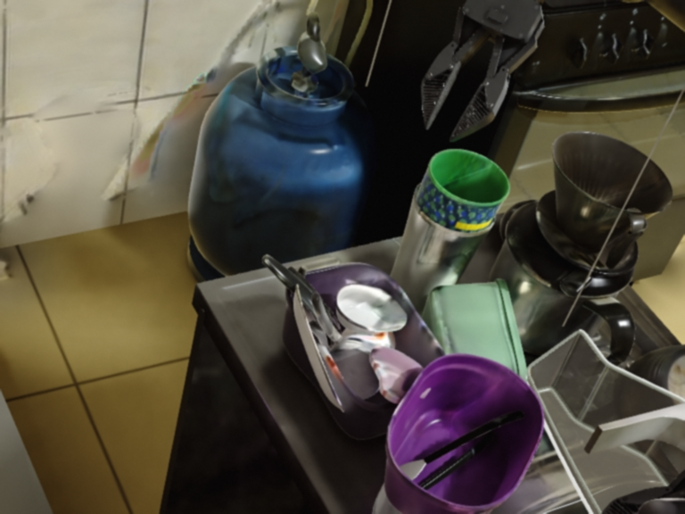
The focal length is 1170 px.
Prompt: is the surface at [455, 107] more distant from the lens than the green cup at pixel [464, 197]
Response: Yes

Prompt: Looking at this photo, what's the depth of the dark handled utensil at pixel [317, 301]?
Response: ~1.16 metres

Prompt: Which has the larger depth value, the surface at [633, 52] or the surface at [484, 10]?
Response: The surface at [633, 52]

